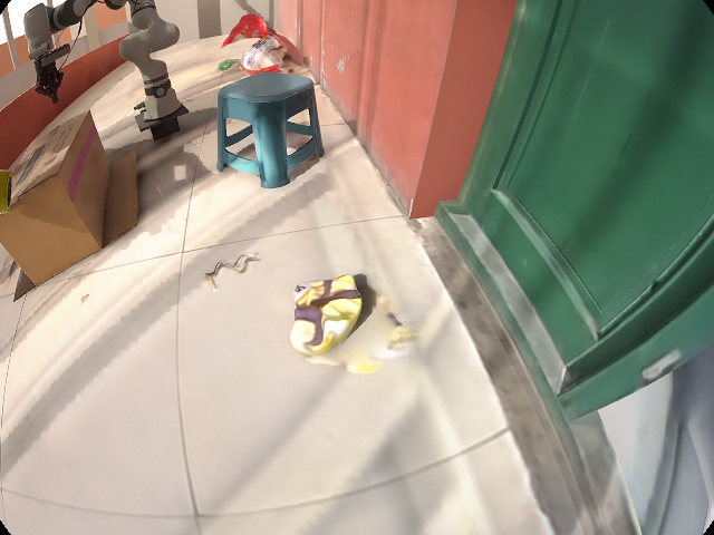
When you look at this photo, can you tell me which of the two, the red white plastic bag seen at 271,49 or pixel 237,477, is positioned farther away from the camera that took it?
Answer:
the red white plastic bag seen at 271,49
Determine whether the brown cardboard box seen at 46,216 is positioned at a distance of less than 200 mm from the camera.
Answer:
no
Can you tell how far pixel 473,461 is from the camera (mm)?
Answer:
approximately 438 mm
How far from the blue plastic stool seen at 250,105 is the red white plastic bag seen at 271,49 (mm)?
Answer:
approximately 1225 mm
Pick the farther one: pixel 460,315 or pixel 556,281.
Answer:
pixel 460,315
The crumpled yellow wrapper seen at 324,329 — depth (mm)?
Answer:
approximately 534 mm
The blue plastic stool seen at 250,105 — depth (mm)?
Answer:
approximately 694 mm
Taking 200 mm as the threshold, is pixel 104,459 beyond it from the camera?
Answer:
yes
